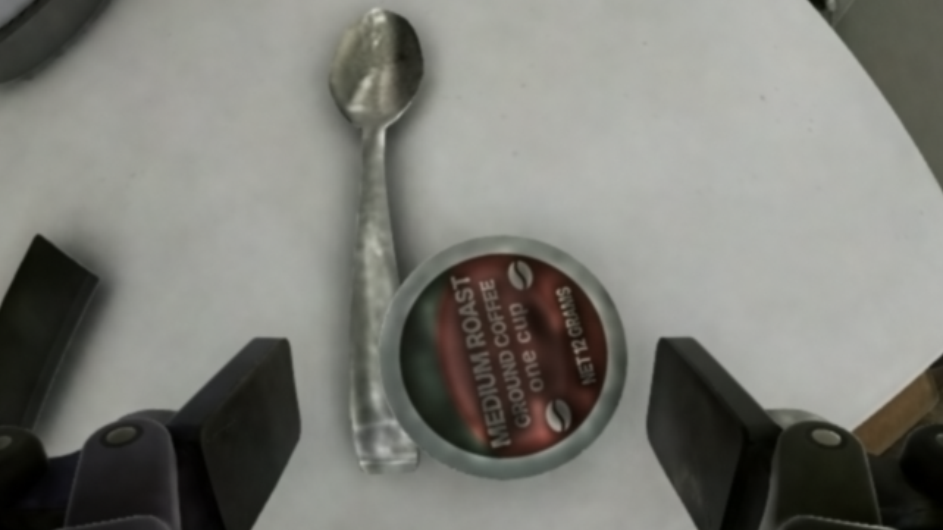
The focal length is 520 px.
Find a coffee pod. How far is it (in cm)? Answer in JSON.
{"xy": [535, 380], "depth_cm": 9.9}
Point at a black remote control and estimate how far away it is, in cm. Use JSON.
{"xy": [38, 348], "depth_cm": 13.2}
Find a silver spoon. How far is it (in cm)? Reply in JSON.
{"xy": [362, 91], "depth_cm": 17.0}
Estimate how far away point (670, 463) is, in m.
0.08
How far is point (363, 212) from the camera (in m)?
0.15
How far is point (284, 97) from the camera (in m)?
0.17
